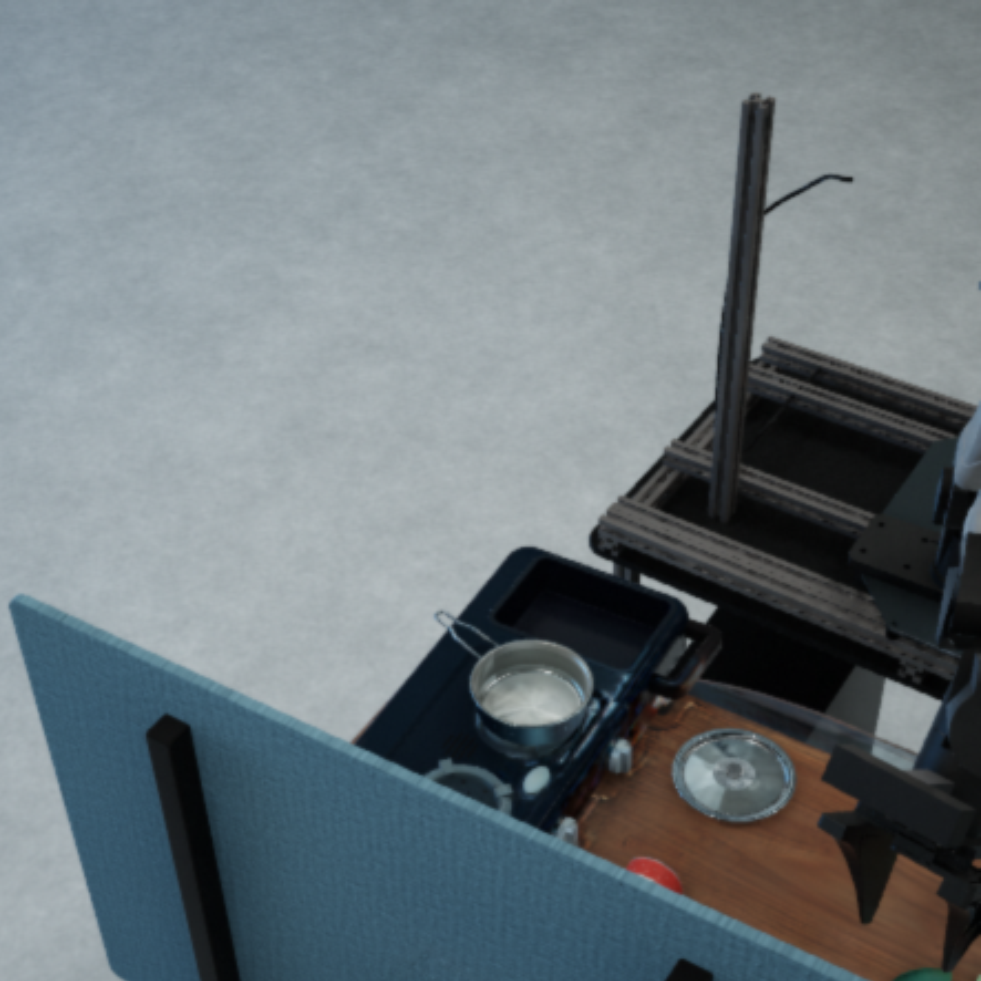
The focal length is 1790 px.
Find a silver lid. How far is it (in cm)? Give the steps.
Location: (742, 776)
Endpoints: (673, 775), (797, 775)
Size in pixels = 797 - 673 = 124 px
True size ≈ 9.9 cm
Distance from the camera = focal length * true size / size in pixels = 1790 * 9.9 / 124 = 142.9 cm
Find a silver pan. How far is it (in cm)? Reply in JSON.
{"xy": [556, 689], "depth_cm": 145.4}
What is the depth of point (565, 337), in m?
3.08
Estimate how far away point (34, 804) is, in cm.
236.4
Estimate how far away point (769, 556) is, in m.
1.60
